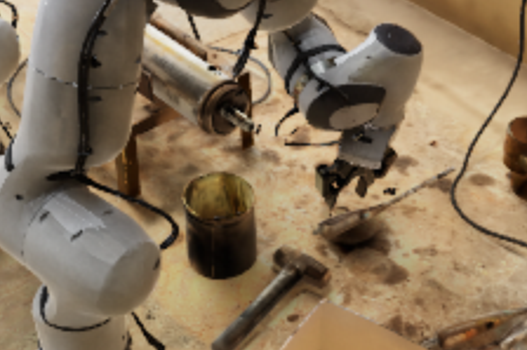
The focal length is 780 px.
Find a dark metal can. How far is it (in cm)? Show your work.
Location: (201, 196)
Opposite edges: (218, 171), (223, 279)
Apparent size = sqrt((223 - 218)^2 + (279 - 171)^2) = 108 px
Physical size ≈ 17.1 cm
Depth = focal length * physical size / apparent size = 780 * 17.1 / 108 = 123.5 cm
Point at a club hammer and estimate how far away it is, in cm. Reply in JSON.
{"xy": [292, 276], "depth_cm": 120.5}
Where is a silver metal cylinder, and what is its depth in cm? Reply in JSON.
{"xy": [208, 90], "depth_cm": 119.4}
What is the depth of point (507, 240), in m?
1.263
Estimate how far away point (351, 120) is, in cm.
105.8
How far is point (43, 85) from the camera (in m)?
0.729
